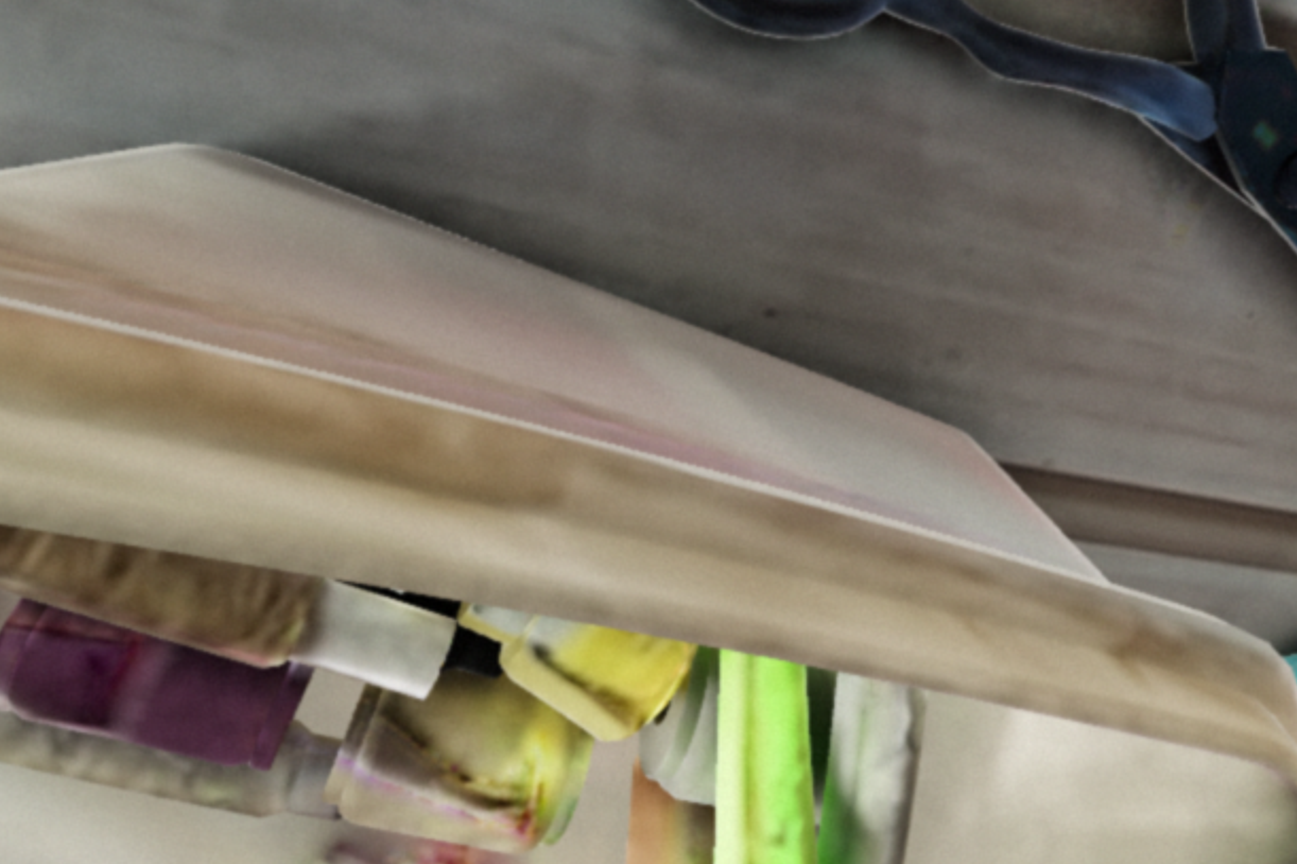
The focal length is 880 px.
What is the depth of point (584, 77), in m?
0.085
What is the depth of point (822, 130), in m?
0.090
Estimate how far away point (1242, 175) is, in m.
0.090
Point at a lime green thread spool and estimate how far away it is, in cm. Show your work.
Pixel: (765, 856)
Edge pixels: (715, 854), (817, 854)
Size in the image = 817 - 715 = 102 px
Physical size ≈ 1.0 cm
Depth = focal length * physical size / size in the image = 880 * 1.0 / 102 = 8.6 cm
